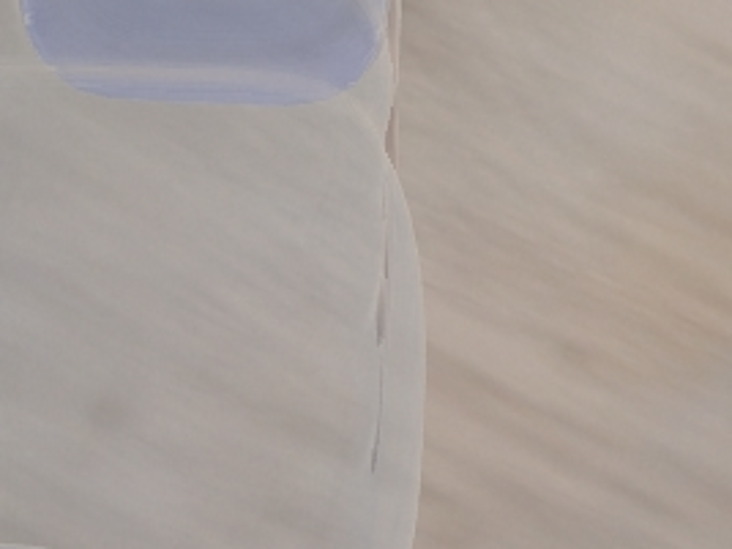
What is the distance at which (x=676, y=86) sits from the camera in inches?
14.09

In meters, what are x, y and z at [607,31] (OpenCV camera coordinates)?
(0.037, -0.037, 0.354)

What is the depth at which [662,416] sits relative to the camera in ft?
1.26

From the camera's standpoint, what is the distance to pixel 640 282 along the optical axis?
0.37 m

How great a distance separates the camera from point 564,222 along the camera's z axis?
0.37m

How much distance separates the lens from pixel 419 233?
1.214ft

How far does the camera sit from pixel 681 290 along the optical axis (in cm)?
37.5

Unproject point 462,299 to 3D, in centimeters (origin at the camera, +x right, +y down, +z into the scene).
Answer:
(1.6, 0.4, 37.6)

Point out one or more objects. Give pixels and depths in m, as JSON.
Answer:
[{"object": "clear plastic bottle", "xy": [189, 34], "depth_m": 0.218}]

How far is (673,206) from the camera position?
0.37m

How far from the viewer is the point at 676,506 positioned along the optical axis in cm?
39.4
